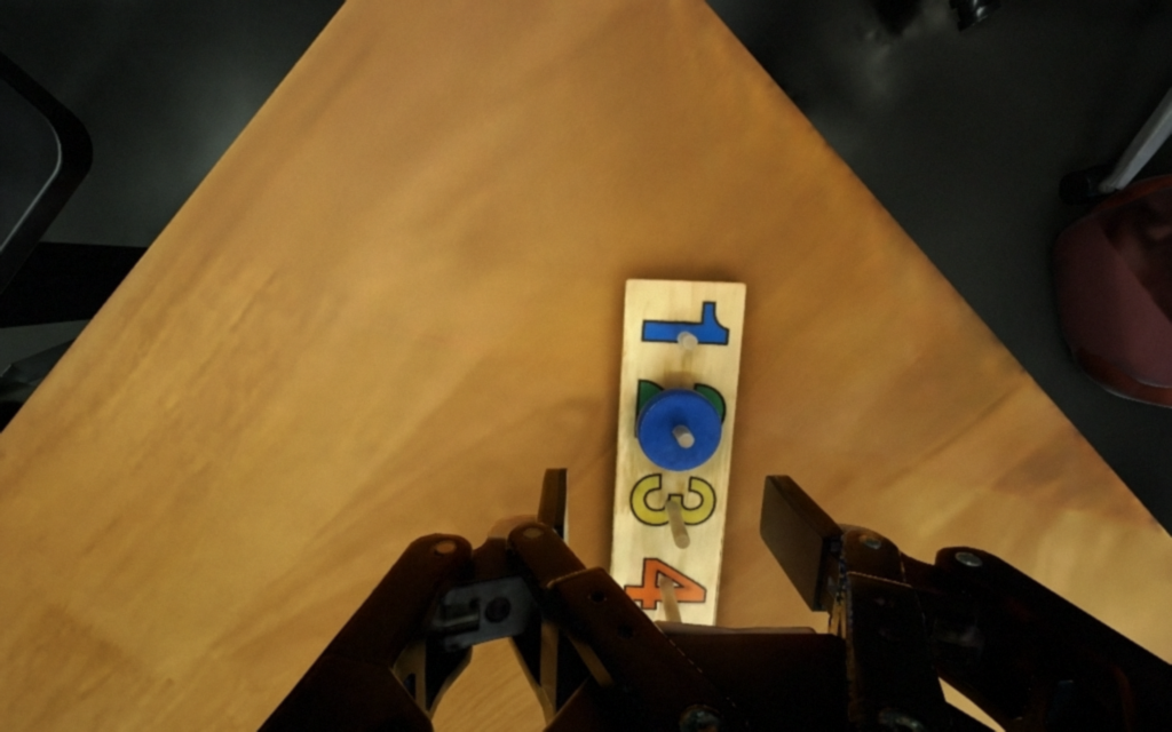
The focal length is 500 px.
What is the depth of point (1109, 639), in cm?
8.6
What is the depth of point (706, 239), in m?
0.232
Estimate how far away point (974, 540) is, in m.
0.261
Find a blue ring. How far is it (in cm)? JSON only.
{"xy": [664, 418], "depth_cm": 22.4}
